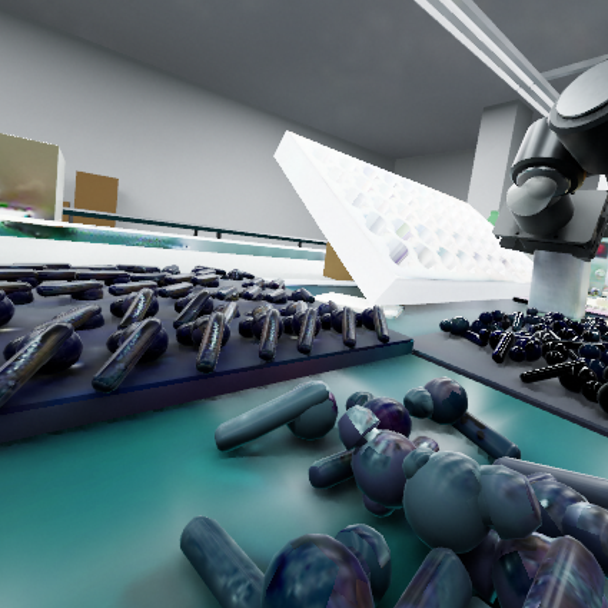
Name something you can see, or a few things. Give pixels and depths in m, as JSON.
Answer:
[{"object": "white tray", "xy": [435, 259], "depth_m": 0.355}, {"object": "earbud", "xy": [23, 354], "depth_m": 0.097}]

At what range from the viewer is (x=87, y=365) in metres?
0.12

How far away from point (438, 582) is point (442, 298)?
35.1cm

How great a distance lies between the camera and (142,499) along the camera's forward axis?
0.08m

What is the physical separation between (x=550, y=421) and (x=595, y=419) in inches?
0.74

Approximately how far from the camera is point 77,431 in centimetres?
10.0

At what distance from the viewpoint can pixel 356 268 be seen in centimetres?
31.3

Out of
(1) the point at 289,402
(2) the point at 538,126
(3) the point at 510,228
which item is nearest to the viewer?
(1) the point at 289,402

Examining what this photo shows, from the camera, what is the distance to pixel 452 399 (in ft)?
0.37

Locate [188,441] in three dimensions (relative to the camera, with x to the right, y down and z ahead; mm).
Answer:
(-31, 37, 100)

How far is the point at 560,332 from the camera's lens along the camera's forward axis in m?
0.23

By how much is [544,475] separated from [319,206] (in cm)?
31.8

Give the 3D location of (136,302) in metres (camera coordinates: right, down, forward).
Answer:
(-0.074, -0.003, 0.155)

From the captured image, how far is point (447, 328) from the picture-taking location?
22.6cm

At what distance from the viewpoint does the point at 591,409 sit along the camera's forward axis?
13.8cm

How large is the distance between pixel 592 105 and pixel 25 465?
0.32 metres

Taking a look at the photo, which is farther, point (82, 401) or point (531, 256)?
point (531, 256)

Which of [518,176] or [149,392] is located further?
[518,176]
